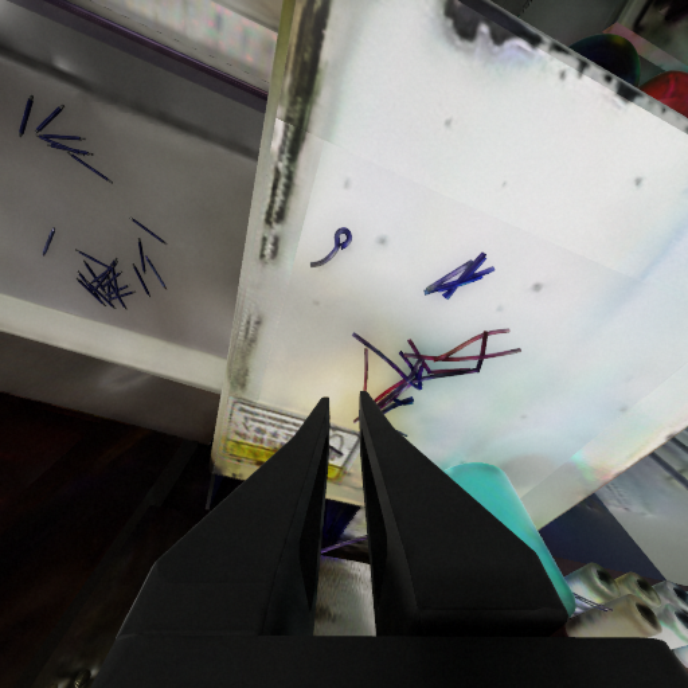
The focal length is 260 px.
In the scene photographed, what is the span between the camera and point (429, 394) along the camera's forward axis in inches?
5.71

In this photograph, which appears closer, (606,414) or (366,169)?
(366,169)

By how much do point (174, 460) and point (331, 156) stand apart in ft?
0.90

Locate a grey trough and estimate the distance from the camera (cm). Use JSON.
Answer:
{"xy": [82, 376], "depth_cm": 18.8}

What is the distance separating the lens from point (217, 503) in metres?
0.23

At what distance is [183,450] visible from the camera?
0.853 ft

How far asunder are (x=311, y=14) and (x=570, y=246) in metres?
0.12

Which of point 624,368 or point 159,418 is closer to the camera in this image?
point 624,368

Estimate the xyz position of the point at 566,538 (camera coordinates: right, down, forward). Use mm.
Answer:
(780, 681, 929)

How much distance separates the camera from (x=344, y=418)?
155 mm

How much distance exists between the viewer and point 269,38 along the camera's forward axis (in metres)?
0.09

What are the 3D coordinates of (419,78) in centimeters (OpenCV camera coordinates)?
(2.4, -8.3, 8.2)

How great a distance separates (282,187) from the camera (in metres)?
0.10

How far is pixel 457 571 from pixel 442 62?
0.412ft

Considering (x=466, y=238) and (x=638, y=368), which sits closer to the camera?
(x=466, y=238)

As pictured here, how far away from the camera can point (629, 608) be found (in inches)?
7.64

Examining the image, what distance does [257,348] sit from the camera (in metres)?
0.13

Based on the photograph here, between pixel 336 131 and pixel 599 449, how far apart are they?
22.5cm
